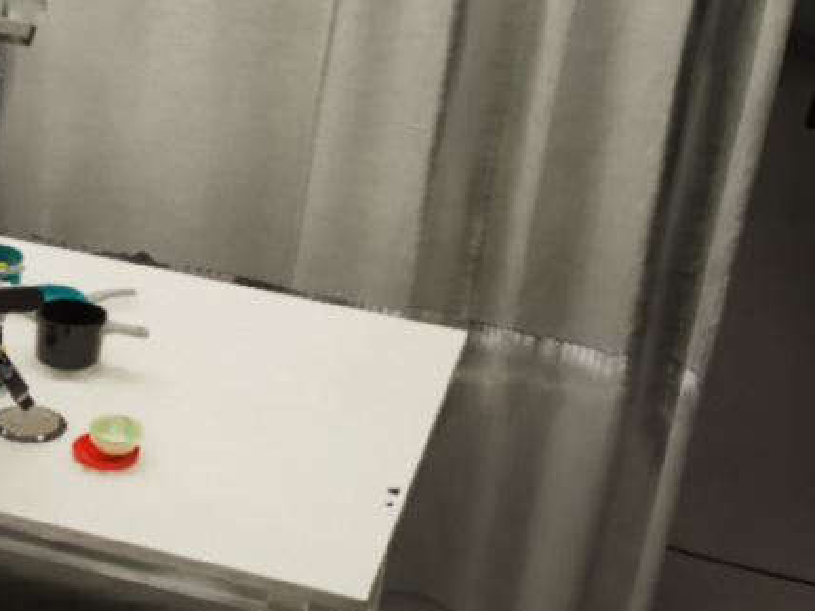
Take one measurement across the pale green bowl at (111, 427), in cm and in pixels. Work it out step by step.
True size: about 7.5 cm
Opposite edges: (91, 434), (142, 434)
Size in the image = 142 - 91 = 51 px
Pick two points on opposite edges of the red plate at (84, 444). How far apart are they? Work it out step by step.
True size: about 9.7 cm
Opposite edges: (72, 445), (134, 462)
Size in the image = sqrt((134 - 72)^2 + (462 - 445)^2) = 64 px
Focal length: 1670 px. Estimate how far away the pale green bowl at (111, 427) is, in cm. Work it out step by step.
Depth = focal length * true size / size in the image = 1670 * 7.5 / 51 = 245.6 cm
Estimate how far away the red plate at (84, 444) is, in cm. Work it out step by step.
Depth = focal length * true size / size in the image = 1670 * 9.7 / 64 = 253.1 cm
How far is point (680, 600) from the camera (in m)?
3.70
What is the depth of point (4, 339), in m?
2.75
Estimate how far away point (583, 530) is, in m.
3.33
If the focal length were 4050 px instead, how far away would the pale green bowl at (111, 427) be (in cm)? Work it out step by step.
Depth = focal length * true size / size in the image = 4050 * 7.5 / 51 = 595.6 cm
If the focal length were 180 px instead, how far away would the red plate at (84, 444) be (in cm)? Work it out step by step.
Depth = focal length * true size / size in the image = 180 * 9.7 / 64 = 27.3 cm
